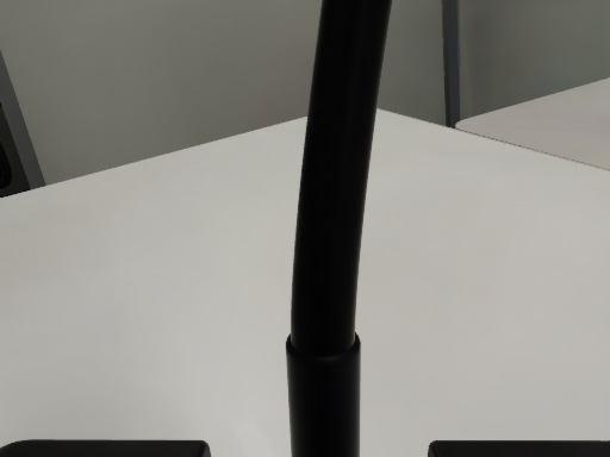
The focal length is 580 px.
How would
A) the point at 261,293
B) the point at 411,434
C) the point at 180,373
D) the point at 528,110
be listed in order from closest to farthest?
the point at 411,434
the point at 180,373
the point at 261,293
the point at 528,110

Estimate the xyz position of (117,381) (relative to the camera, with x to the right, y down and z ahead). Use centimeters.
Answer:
(-10.4, 8.5, 32.4)

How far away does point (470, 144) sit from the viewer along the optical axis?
0.603m

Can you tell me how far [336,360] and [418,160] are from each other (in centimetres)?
51.5

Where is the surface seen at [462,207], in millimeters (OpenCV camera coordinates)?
(126, -17, 466)

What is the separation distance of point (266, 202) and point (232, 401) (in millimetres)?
267

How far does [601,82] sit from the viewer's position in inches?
29.61

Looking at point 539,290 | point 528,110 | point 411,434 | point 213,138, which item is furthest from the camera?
point 213,138

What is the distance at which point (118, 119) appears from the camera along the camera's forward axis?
1.184 m

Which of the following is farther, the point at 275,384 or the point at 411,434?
the point at 275,384

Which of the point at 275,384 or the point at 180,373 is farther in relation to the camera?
the point at 180,373

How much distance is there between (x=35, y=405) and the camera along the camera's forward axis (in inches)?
12.43

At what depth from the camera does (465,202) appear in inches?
18.63

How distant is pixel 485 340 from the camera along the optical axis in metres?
0.309

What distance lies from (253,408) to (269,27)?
1090 millimetres

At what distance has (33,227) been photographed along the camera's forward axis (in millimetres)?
568

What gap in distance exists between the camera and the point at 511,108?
69.9cm

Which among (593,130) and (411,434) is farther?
(593,130)

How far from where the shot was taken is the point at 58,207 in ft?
2.009

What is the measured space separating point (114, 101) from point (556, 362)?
1.067m

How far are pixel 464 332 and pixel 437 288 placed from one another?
0.048 m

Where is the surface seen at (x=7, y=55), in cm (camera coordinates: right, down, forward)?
(-54.4, -31.7, 107.0)

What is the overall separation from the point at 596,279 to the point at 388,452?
18.0 cm
